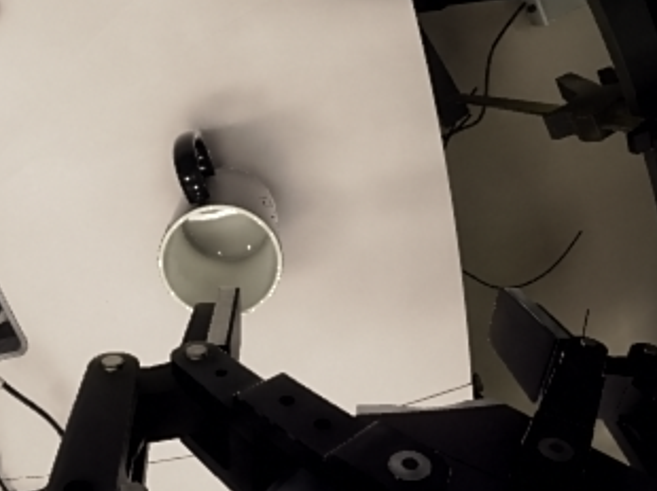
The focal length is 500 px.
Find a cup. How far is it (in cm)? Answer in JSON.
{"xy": [236, 252], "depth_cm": 41.9}
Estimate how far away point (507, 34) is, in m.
1.063
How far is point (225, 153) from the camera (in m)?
0.394
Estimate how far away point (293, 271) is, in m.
0.435
